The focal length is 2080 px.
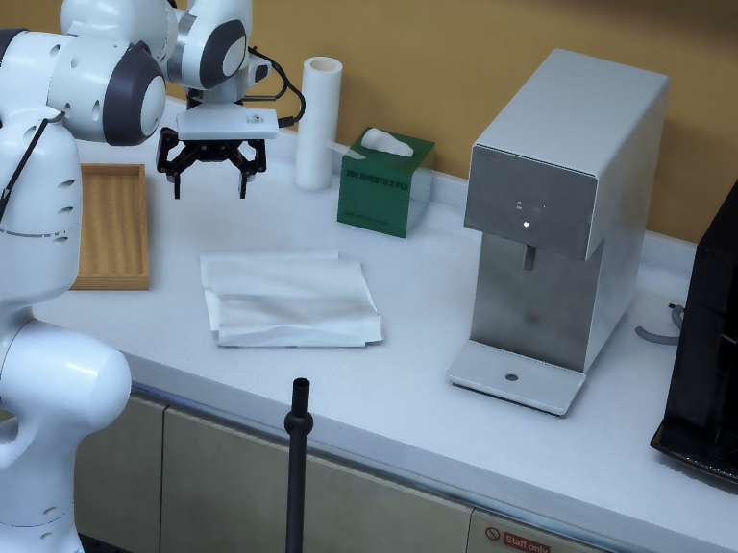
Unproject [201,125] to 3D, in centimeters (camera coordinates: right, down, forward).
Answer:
(-22.0, -19.8, 272.4)

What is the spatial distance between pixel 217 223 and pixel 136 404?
378mm

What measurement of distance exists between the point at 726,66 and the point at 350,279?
2.091 ft

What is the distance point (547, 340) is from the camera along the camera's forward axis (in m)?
2.93

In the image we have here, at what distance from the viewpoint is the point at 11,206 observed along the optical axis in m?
2.23

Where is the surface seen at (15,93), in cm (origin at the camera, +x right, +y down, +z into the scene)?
(-38.5, -20.0, 226.8)

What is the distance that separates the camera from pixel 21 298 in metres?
2.28

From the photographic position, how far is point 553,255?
2.85 meters

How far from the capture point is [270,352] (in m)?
2.95

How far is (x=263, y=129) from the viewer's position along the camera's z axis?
273.8 centimetres

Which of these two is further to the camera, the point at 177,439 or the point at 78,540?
the point at 177,439

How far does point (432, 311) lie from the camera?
10.084ft

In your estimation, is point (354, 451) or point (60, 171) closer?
point (60, 171)

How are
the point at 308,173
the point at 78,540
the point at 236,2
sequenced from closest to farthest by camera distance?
the point at 78,540, the point at 236,2, the point at 308,173

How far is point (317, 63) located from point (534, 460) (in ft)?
2.65

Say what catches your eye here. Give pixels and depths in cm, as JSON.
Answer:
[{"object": "white paper roll", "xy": [313, 90], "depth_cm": 324.1}, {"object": "wooden tray wall", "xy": [89, 169], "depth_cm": 331.0}, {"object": "white paper towel", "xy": [240, 302], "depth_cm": 303.4}, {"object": "green tissue box", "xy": [395, 195], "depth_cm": 320.4}]

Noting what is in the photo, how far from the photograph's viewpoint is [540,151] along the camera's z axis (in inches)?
106.35

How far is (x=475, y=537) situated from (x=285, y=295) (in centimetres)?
47.8
